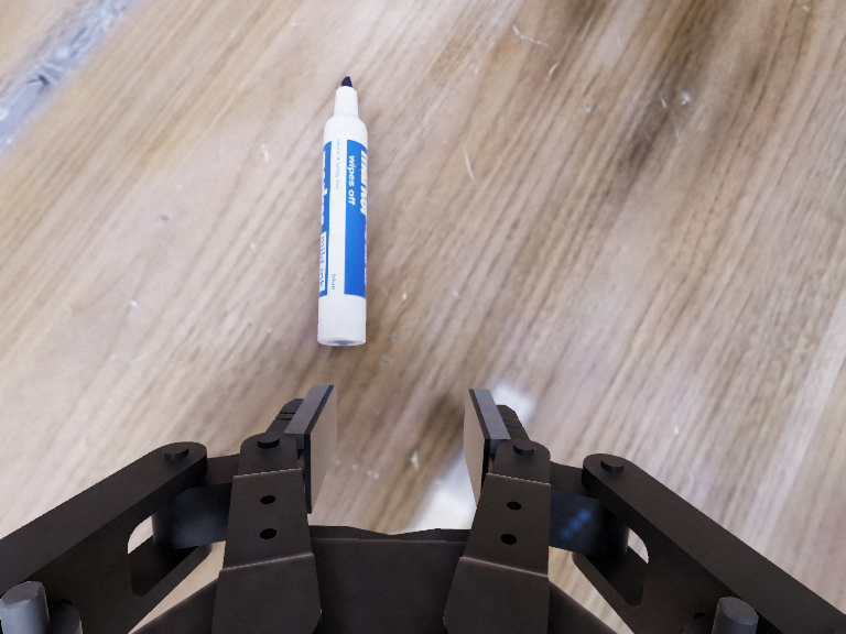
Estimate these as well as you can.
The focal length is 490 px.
Measure the sideways offset of the surface at (104,284) from the jaws. Use a full sentence.
Answer:
The horizontal offset in the image from the tool tip to the surface at (104,284) is 121 mm left.
Measure the sideways offset of the surface at (495,8) from the jaws. Use a full sentence.
Answer:
The horizontal offset in the image from the tool tip to the surface at (495,8) is 43 mm right.
Measure the sideways offset of the surface at (724,387) from the jaws. Use a full sentence.
Answer:
The horizontal offset in the image from the tool tip to the surface at (724,387) is 131 mm right.
How far away does the surface at (104,284) sit from the point where this was shot? Use a full sentence.
Answer:
The surface at (104,284) appears at a camera distance of 198 mm.
Given the gripper's current pointing direction, how far ahead of the fingertips is the surface at (495,8)? Use a full sentence.
Answer:
The forward distance from the fingertips along the gripper's pointing direction to the surface at (495,8) is 117 mm.
